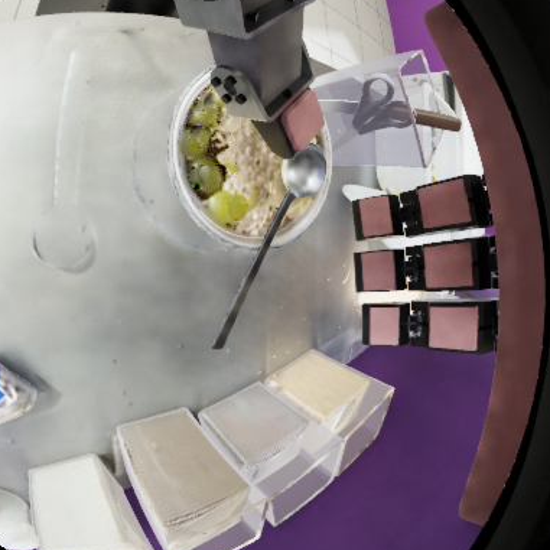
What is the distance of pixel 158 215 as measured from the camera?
0.190m

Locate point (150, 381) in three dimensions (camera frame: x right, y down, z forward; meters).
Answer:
(-0.114, 0.100, 0.216)

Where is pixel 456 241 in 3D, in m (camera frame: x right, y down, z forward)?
(0.099, -0.017, 0.122)

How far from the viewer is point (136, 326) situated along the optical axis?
0.198 m

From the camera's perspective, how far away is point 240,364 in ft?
0.932

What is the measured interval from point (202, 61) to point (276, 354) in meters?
0.322

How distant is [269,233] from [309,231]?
0.140 meters

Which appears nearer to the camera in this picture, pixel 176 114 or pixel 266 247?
pixel 176 114

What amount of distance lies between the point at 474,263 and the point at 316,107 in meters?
0.115

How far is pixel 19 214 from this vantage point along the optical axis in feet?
0.388

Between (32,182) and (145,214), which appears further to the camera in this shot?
(145,214)

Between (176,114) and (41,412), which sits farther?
(41,412)

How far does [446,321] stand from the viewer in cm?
12.3

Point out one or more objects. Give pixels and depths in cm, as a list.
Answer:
- long steel spoon (303, 182): 17.9 cm

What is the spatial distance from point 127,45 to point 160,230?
15.6 cm

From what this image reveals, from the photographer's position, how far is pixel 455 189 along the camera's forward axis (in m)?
0.115

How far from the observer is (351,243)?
1.206ft

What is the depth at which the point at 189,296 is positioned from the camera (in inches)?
8.86
